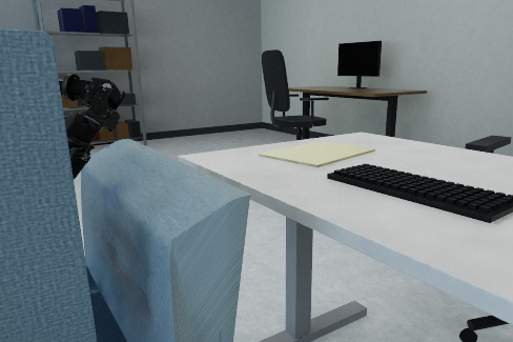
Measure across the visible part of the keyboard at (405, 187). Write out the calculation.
Real size ≈ 35.3 cm
Opposite edges: (334, 172), (512, 211)
Size in the image = √((512 − 334)² + (211 − 172)²) = 182 px
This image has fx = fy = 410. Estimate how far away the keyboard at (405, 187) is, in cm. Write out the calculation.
Distance from the camera = focal length × real size ÷ size in the image = 410 × 35.3 ÷ 182 = 79.5 cm
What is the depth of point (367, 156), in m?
1.157
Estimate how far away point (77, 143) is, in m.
0.714
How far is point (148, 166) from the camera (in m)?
0.746
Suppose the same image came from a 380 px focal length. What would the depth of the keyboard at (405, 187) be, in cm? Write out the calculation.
Distance from the camera = focal length × real size ÷ size in the image = 380 × 35.3 ÷ 182 = 73.7 cm
